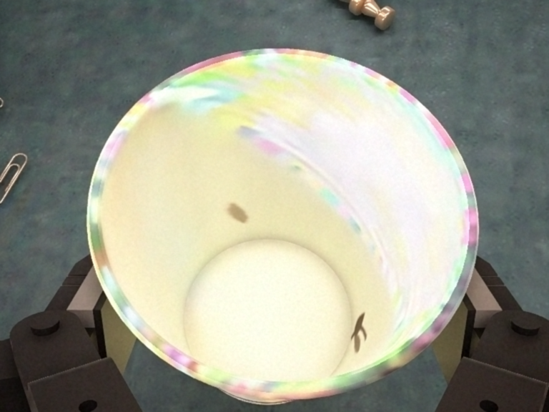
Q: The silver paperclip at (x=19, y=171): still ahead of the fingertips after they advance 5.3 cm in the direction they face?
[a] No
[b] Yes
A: [b] Yes
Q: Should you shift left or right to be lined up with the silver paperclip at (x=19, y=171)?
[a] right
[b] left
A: [b] left
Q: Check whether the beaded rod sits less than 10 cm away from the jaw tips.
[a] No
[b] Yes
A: [a] No
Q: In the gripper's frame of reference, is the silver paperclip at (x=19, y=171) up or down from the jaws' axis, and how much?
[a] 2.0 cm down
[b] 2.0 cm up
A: [a] 2.0 cm down
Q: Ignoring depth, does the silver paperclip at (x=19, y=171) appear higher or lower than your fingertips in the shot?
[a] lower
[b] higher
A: [b] higher
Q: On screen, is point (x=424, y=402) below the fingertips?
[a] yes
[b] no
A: [a] yes
